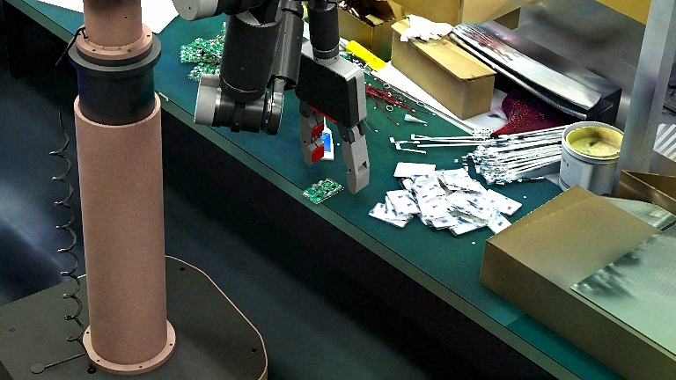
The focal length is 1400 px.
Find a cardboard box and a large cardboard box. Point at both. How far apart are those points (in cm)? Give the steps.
Cardboard box: at (439, 68), depth ≈ 282.2 cm
Large cardboard box: at (558, 229), depth ≈ 239.6 cm
Difference in the image plane ≈ 35.6 cm
Depth difference = 282.2 - 239.6 = 42.6 cm
Distance = √(difference in the image plane² + depth difference²) = √(35.6² + 42.6²) = 55.5 cm
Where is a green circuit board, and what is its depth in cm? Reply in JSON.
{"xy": [322, 192], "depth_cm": 259.7}
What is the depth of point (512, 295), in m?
2.367
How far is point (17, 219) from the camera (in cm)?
364.5
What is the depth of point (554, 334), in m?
2.320
